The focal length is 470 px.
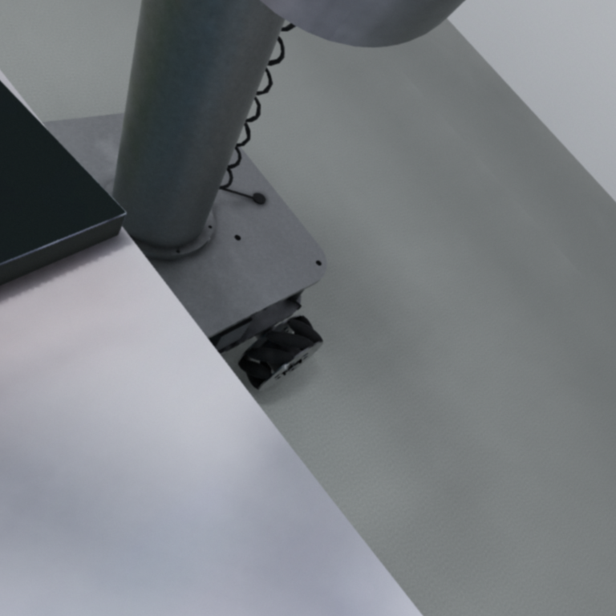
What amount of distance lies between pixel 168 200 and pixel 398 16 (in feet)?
2.321

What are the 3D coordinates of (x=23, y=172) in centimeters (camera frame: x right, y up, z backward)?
(-15.1, 7.2, -26.7)

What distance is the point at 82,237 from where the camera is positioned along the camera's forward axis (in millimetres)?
268

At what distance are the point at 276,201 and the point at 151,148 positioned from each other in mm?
382

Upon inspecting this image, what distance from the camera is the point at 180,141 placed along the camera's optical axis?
0.648 m

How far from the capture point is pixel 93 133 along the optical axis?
911mm

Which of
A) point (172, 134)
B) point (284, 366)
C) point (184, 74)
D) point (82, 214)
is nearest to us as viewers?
point (82, 214)

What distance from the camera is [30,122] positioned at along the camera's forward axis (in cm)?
28.5

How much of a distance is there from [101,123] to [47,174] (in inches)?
29.73

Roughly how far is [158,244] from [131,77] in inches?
10.57

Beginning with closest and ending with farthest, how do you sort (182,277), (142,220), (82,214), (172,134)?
1. (82,214)
2. (172,134)
3. (142,220)
4. (182,277)

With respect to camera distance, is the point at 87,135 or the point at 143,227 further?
the point at 87,135

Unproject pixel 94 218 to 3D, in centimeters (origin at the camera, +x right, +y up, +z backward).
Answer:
(-11.6, 4.9, -27.0)

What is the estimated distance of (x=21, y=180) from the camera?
0.865 feet

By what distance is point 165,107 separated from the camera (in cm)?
61.2

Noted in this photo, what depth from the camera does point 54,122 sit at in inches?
34.94

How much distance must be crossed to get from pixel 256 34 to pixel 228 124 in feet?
0.426

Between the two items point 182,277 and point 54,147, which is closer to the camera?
point 54,147

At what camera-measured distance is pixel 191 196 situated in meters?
0.741

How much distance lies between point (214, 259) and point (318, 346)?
12.60 inches

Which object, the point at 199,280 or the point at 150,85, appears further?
the point at 199,280

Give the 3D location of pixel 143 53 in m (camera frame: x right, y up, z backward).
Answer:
(-0.193, 0.302, -0.583)

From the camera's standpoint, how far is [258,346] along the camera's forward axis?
1030mm
